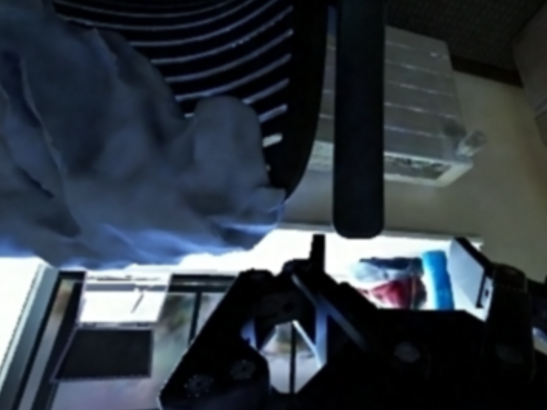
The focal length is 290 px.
<question>Identify whichever of the blue grey cloth near (57, 182) and the surface at (398, 395) lies farther from the camera.
(1) the surface at (398, 395) (2) the blue grey cloth near (57, 182)</question>
<answer>(2) the blue grey cloth near (57, 182)</answer>
<question>What's the range from the camera to the surface at (521, 330)?
(1) 3.2 cm (2) 6.3 cm</question>
<answer>(2) 6.3 cm</answer>
<question>Tell me which of the surface at (241, 94) and the surface at (469, 252) sits nearer to the lens.
(1) the surface at (469, 252) (2) the surface at (241, 94)</question>
<answer>(1) the surface at (469, 252)</answer>
<question>how far apart the blue grey cloth near (57, 182) and the surface at (253, 241)
(1) 11.0 cm (2) 34.7 cm (3) 19.6 cm (4) 61.6 cm</question>
<answer>(3) 19.6 cm</answer>
